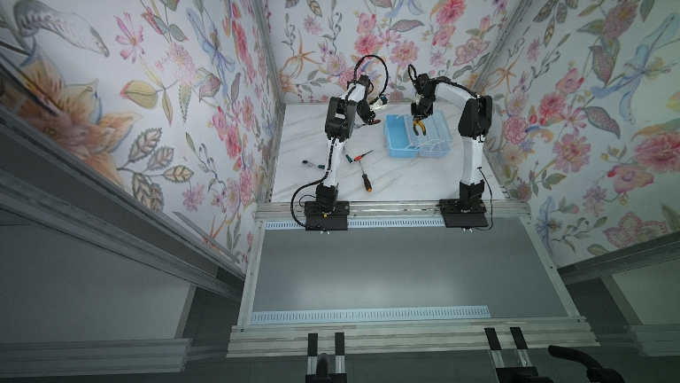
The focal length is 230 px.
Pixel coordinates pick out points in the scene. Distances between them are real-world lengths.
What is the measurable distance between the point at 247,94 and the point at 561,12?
128.8cm

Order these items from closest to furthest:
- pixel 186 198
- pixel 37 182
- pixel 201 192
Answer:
1. pixel 37 182
2. pixel 186 198
3. pixel 201 192

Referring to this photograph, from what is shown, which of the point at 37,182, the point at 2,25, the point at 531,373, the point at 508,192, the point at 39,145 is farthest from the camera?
the point at 508,192

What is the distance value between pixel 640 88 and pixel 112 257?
6.178ft

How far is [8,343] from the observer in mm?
753

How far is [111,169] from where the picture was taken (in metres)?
0.37

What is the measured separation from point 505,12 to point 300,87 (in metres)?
1.09

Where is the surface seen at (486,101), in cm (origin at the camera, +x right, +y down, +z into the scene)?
(50.7, -31.1, 79.2)

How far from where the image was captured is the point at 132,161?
0.41 meters

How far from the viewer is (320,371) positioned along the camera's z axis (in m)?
0.49

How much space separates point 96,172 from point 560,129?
54.27 inches

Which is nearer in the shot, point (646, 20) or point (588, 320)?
point (646, 20)

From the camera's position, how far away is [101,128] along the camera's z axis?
13.91 inches

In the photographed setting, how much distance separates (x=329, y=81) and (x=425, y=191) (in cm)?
84.4

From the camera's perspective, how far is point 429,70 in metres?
1.32

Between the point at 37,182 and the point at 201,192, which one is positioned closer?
the point at 37,182

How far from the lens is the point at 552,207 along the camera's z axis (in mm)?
942

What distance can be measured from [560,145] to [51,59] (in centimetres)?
138.2

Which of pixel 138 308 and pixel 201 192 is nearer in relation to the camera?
pixel 201 192

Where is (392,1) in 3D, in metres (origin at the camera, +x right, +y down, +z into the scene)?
(0.240, -0.865, 1.042)

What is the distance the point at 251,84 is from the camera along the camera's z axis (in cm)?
99.8

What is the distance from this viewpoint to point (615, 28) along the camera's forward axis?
724 millimetres

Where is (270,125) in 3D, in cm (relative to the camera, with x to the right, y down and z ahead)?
(-39.2, -37.2, 129.1)
